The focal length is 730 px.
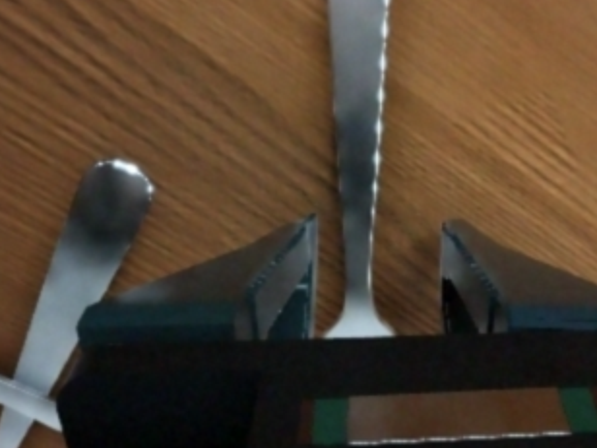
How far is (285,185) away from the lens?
0.188 m

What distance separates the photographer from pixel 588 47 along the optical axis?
0.537 ft

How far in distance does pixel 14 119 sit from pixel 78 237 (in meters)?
0.033

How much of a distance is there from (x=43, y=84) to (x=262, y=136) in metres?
0.053

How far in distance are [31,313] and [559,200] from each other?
5.77 inches

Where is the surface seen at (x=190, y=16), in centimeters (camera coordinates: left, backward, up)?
(2.5, -16.8, 4.8)

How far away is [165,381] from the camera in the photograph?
3.59 inches

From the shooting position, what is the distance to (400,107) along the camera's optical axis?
0.175 metres

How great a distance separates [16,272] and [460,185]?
0.395ft

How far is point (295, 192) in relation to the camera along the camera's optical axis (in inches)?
7.43

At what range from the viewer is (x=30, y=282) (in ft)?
0.682

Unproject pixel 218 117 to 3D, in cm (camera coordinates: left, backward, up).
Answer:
(1.9, -18.0, 2.6)

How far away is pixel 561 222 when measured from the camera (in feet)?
0.617

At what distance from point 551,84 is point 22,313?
154 mm

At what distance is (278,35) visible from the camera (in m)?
0.168

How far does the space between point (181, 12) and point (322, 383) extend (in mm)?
109

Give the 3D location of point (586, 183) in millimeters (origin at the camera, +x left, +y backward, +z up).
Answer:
(-75, -182, 10)

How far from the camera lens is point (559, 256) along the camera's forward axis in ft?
0.634
